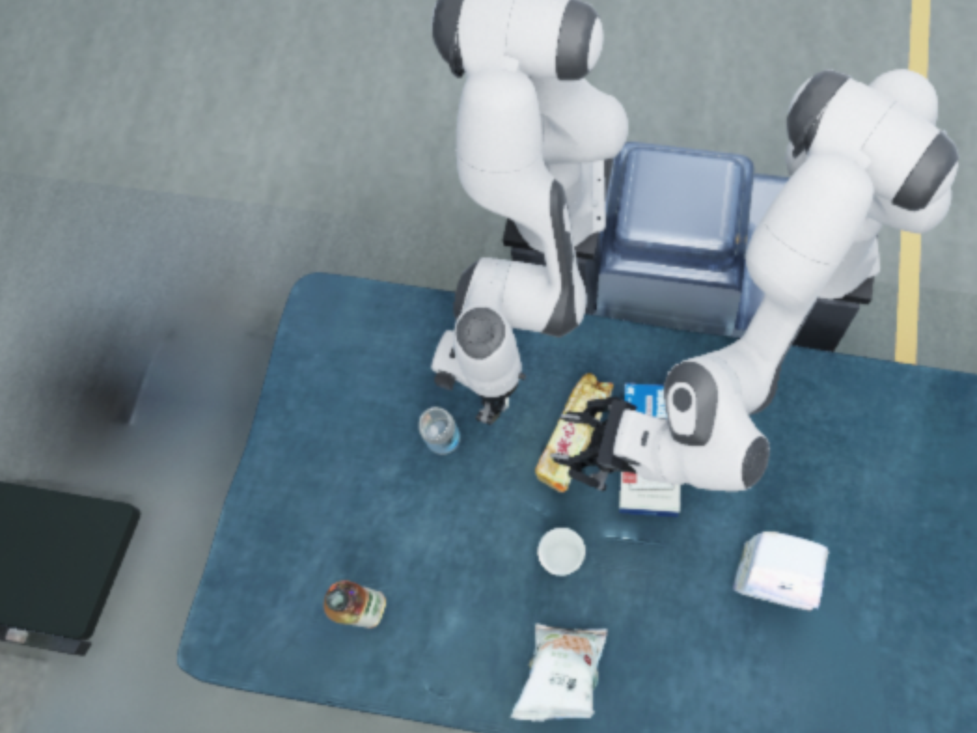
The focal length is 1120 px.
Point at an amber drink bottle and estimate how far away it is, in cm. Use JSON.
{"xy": [371, 607], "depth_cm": 173.8}
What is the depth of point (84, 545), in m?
2.558
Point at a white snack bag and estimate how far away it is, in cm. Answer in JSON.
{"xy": [565, 664], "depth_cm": 169.7}
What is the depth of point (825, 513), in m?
1.868
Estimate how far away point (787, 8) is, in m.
3.123
